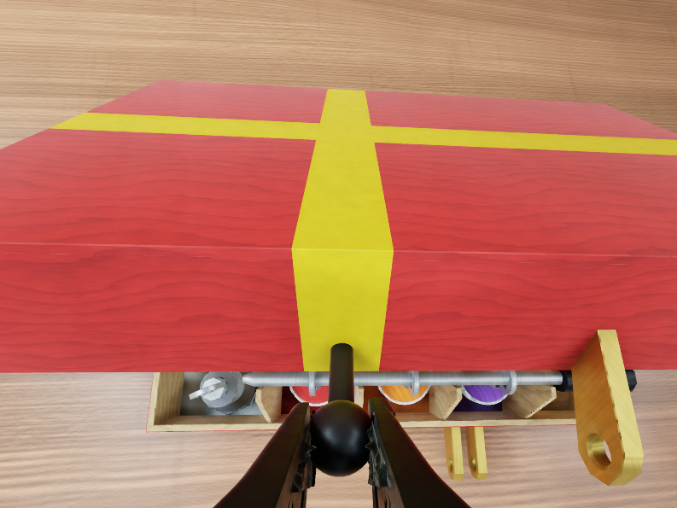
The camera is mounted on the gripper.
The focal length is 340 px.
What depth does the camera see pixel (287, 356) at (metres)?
0.104 m
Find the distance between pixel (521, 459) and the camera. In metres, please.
0.232 m
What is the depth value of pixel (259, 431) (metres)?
0.243 m
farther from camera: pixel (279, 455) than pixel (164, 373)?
no
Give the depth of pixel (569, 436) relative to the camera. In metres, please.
0.235 m
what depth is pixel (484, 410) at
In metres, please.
0.236 m
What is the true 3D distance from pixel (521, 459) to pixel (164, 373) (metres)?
0.257 m
